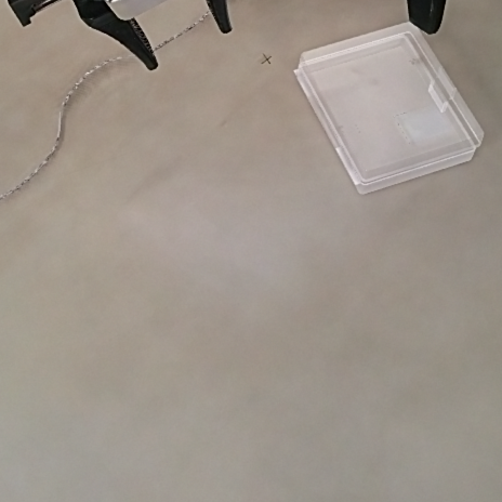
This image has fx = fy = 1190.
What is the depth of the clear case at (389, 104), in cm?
85.2
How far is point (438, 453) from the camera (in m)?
0.700
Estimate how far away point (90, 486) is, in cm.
69.0
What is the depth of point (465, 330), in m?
0.746
